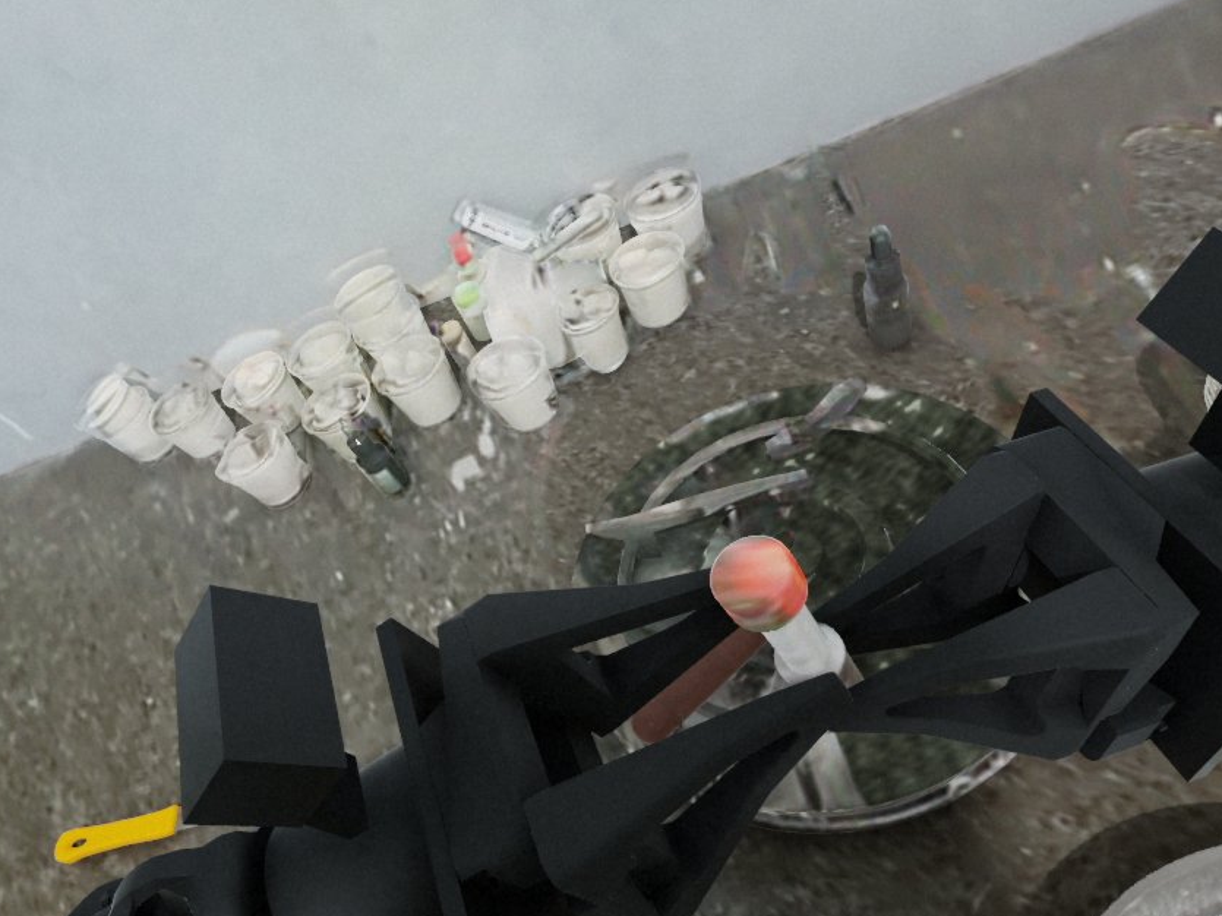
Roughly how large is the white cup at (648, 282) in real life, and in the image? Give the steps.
Actual span: about 6.7 cm
Opposite edges: (644, 232), (652, 327)
Apparent span = sqrt((652 - 644)^2 + (327 - 232)^2) = 95 px
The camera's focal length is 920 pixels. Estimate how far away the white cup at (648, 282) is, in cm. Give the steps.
Depth = focal length * actual span / apparent span = 920 * 6.7 / 95 = 64.9 cm
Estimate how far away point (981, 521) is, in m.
0.253
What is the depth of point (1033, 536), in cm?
26.3
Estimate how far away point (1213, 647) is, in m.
0.241
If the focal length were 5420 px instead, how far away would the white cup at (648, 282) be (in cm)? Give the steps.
Depth = focal length * actual span / apparent span = 5420 * 6.7 / 95 = 382.3 cm
